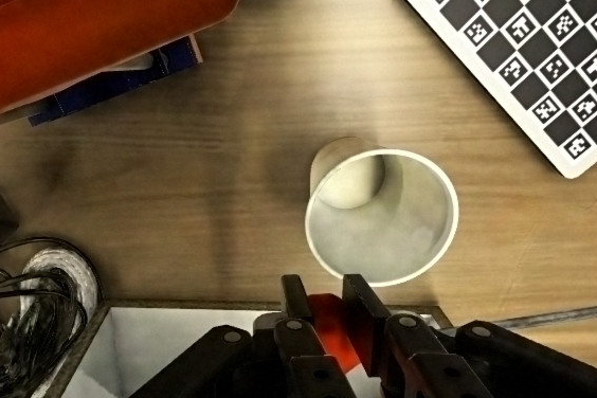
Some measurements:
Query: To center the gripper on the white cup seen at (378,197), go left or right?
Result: right
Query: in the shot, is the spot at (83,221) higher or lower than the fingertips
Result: higher
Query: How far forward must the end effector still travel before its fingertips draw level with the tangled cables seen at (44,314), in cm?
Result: 20.9
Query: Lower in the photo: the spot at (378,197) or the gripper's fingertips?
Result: the gripper's fingertips
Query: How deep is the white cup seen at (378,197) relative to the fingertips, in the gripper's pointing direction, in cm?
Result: 18.5
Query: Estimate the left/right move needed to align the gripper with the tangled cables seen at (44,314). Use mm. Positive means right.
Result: -210
